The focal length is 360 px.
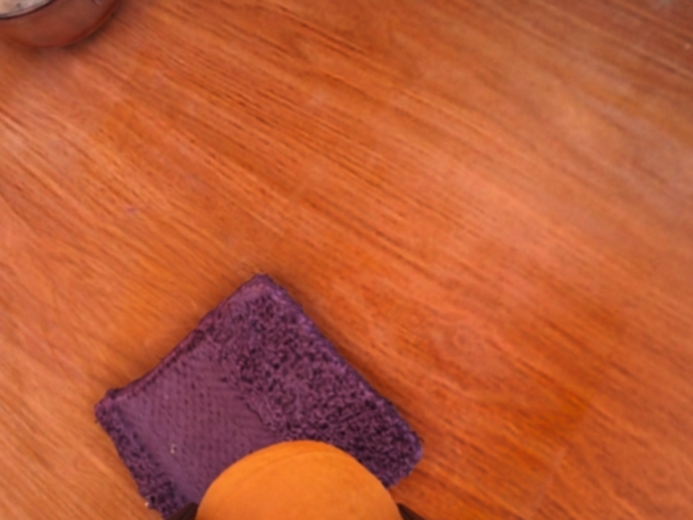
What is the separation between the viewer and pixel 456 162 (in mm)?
182

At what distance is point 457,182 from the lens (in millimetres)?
181

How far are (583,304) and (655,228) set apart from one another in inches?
1.80

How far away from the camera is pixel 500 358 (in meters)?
0.173

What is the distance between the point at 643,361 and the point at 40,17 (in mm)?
315

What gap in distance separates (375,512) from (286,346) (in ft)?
0.266

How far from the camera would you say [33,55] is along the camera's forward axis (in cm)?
17.6

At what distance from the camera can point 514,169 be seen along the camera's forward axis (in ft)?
0.600

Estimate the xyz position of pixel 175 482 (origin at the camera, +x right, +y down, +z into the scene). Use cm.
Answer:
(-7.3, 9.4, 14.4)

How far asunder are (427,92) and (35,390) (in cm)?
24.2

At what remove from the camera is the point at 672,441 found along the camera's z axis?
17.4 centimetres

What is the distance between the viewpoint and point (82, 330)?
163 millimetres

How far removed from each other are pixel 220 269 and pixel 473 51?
16.1cm

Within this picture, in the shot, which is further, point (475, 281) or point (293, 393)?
point (475, 281)

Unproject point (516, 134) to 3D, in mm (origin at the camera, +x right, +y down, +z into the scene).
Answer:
(77, -58, 184)

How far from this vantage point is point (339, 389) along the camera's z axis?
15.0 cm

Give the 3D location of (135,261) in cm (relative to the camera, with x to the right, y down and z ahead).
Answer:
(-10.6, 0.1, 16.8)

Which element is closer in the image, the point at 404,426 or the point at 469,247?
the point at 404,426

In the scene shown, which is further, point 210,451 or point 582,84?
point 582,84

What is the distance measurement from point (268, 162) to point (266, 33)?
0.222ft

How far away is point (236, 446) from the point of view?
147mm
